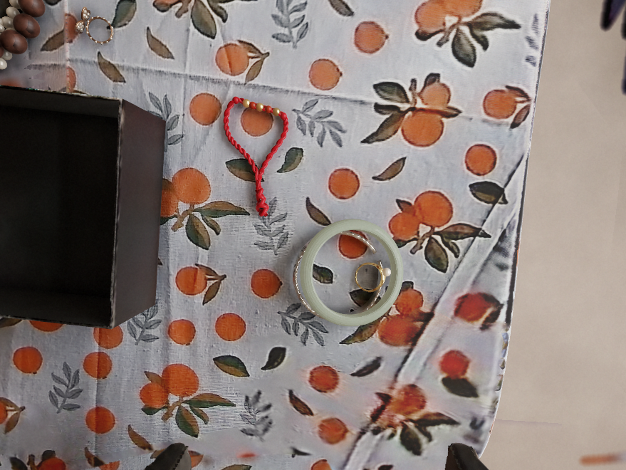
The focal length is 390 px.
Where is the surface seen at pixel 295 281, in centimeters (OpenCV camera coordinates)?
(-1.2, 3.3, 26.7)

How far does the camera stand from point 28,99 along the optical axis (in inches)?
9.59

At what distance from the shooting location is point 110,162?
27.7 centimetres

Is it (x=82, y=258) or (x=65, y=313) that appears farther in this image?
(x=82, y=258)

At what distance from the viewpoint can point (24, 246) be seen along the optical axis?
0.28 meters

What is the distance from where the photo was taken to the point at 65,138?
0.28 meters

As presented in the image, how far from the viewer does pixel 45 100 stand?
0.24 metres

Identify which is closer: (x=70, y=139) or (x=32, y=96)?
(x=32, y=96)

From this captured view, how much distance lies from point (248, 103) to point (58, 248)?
6.73 inches

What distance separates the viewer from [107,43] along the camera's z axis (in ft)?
0.89

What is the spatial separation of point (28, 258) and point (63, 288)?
32 millimetres

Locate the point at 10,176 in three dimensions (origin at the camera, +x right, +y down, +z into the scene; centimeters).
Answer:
(-21.1, -4.1, 28.1)

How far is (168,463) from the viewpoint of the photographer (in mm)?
79

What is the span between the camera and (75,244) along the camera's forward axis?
0.28 meters

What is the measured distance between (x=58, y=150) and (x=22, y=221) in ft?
0.19

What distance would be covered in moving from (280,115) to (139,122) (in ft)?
0.29
